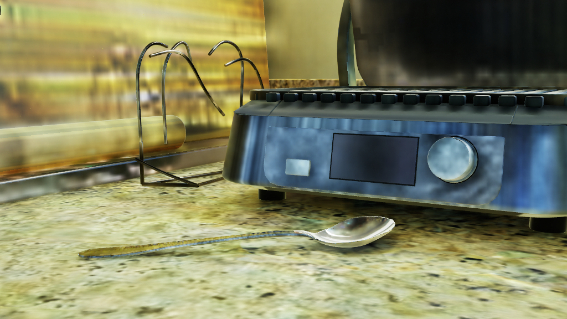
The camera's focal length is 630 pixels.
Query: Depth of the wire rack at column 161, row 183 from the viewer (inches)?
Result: 23.5
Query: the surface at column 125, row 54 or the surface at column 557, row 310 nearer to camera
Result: surface at column 557, row 310
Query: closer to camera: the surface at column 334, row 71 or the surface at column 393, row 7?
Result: surface at column 393, row 7
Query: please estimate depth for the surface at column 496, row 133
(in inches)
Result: 15.7
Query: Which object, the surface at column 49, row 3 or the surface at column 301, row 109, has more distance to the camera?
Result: surface at column 49, row 3
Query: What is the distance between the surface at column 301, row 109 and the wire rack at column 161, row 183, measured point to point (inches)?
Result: 7.2
